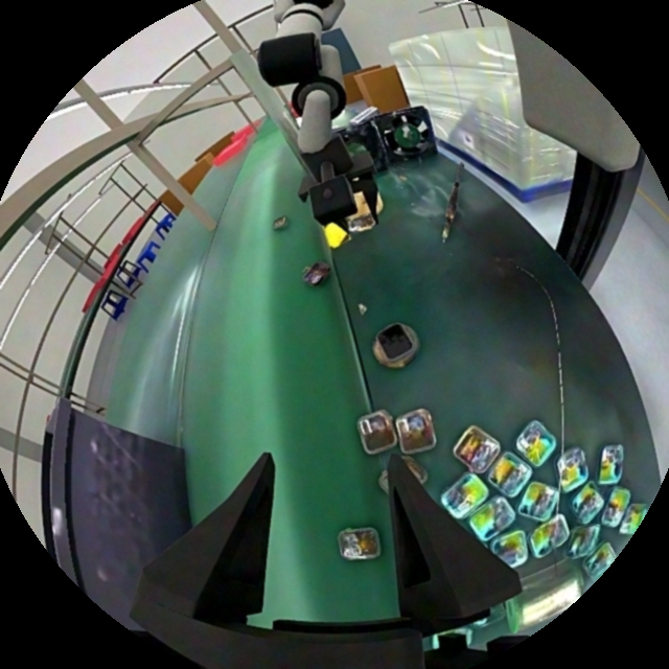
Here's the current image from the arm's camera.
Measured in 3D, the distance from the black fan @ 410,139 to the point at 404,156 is 49mm.
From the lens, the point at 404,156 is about 474mm away.
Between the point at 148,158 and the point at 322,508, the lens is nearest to the point at 322,508.
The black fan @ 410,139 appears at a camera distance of 431mm.
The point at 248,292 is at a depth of 473mm.
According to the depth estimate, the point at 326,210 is 217mm from the camera.
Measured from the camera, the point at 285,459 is 283mm away.
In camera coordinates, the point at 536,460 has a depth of 164mm.
